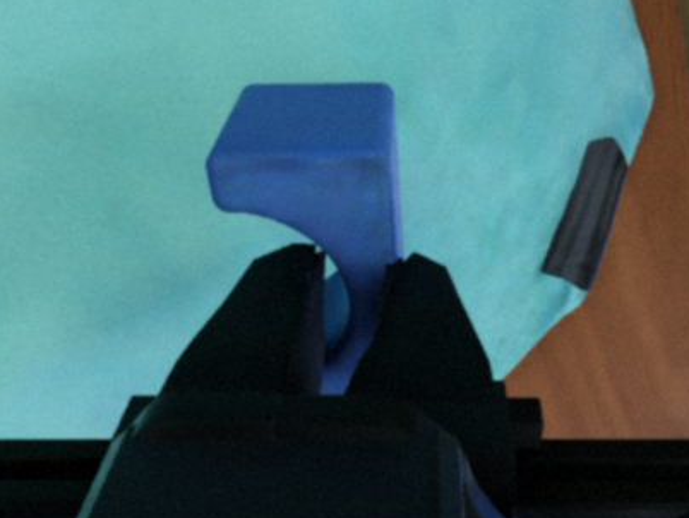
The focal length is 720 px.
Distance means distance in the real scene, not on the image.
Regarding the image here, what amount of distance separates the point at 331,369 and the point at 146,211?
64mm

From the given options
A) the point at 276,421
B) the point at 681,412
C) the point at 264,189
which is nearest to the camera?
the point at 276,421

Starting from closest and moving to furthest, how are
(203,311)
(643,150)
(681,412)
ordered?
1. (203,311)
2. (643,150)
3. (681,412)

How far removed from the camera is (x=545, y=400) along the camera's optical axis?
275 mm

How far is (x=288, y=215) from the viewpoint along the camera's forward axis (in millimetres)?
117

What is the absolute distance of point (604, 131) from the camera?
235 mm

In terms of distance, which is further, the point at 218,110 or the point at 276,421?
the point at 218,110

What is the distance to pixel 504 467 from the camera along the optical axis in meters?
0.08

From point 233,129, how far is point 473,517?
77 mm

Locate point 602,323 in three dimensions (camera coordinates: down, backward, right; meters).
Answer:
(0.025, -0.277, 0.101)

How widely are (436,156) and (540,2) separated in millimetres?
57

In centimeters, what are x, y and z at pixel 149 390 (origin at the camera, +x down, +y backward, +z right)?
(3.2, -18.8, -4.8)

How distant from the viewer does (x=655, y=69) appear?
24.4 centimetres

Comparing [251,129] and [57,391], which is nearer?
[251,129]

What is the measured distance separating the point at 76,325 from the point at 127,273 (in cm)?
1.6

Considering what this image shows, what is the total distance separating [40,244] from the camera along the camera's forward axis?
163 mm

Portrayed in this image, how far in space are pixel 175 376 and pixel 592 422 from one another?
9.39 inches

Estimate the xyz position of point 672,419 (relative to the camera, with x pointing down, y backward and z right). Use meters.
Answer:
(0.075, -0.329, 0.153)

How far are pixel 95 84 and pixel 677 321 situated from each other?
255mm

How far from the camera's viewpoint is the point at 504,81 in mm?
210

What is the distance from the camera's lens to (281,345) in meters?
0.10

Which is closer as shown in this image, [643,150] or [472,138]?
[472,138]

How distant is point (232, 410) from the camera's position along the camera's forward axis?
58 mm
